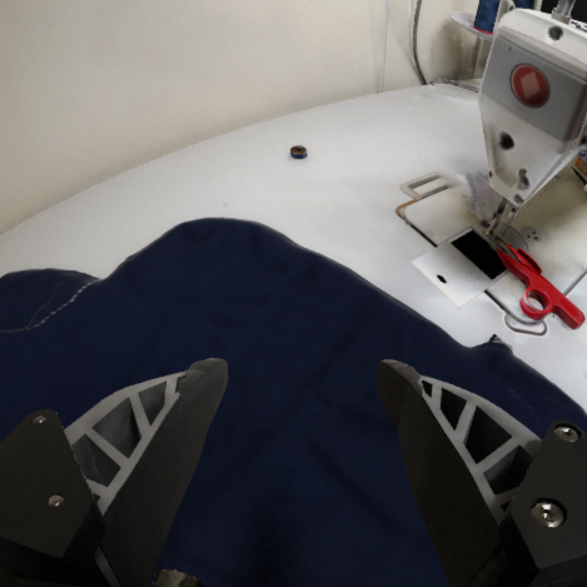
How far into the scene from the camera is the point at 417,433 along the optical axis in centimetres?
8.5

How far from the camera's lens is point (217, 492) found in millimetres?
206

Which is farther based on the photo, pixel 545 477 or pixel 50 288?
pixel 50 288

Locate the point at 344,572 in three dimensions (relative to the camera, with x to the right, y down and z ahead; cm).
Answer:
(2.7, 15.5, 17.4)

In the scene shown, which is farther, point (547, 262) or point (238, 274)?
point (547, 262)

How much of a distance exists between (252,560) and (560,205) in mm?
497

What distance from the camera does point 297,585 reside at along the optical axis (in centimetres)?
16.9

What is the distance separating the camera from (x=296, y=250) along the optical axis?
1.064 ft

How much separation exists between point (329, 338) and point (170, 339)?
0.116 meters

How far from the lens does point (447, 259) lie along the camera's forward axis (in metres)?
0.339

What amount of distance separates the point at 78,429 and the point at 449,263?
0.333 m

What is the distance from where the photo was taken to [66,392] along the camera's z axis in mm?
245

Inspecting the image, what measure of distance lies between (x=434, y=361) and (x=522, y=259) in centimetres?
16.3

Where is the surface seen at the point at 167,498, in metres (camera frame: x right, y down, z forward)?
(-0.028, 0.044, 0.072)

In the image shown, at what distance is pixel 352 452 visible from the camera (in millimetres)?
218

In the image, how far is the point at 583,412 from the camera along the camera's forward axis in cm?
22.6

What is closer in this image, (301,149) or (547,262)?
(547,262)
